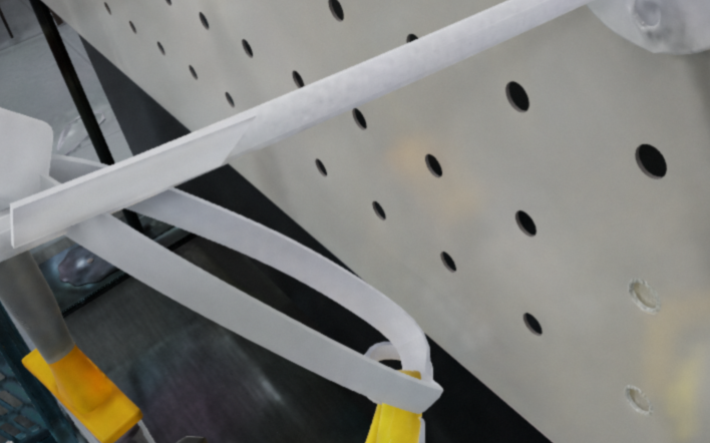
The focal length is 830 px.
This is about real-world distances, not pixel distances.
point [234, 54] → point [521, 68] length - 136 millimeters.
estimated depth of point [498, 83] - 146 millimeters.
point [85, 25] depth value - 422 millimeters.
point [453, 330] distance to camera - 218 millimeters.
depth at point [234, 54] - 255 millimeters.
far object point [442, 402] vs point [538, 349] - Point [442, 402].
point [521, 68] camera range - 139 millimeters.
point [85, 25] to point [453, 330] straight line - 289 millimeters.
